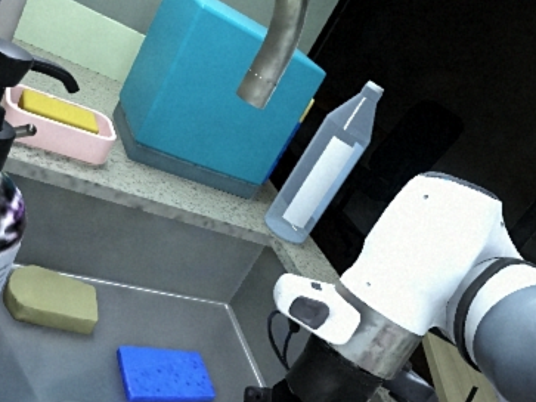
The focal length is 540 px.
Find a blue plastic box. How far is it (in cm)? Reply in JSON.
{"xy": [208, 43], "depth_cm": 70.7}
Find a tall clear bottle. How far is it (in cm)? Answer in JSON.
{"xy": [328, 167], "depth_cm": 76.8}
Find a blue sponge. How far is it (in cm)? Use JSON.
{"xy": [158, 376], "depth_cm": 64.9}
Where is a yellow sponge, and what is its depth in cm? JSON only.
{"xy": [74, 312], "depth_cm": 64.1}
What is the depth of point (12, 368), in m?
0.56
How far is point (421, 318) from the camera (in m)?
0.44
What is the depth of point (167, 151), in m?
0.77
